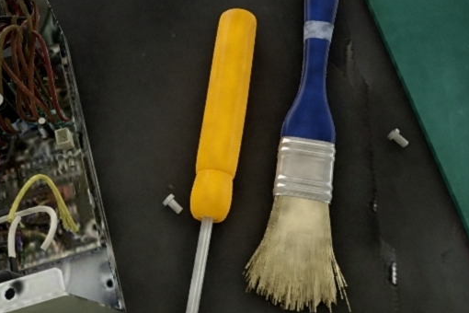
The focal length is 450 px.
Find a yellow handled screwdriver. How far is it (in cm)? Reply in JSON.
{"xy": [234, 52], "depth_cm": 20.7}
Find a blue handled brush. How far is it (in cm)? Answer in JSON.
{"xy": [299, 234], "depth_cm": 18.3}
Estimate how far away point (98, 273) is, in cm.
19.0
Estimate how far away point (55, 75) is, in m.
0.217
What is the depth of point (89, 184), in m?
0.205
